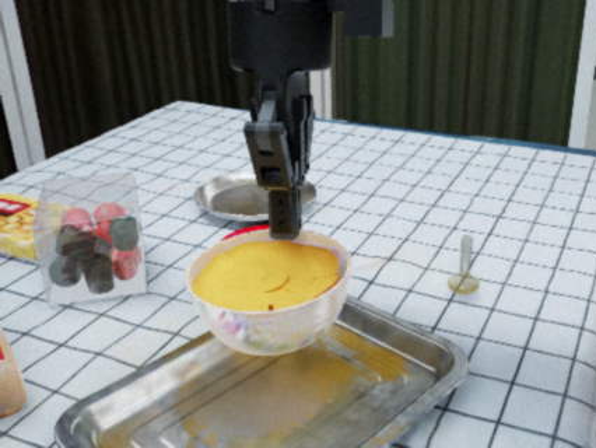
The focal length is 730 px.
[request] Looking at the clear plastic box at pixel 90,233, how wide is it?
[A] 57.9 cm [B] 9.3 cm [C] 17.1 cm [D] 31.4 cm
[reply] B
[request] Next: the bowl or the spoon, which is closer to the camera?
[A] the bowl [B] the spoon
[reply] A
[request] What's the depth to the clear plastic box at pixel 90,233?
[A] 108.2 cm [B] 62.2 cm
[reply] B
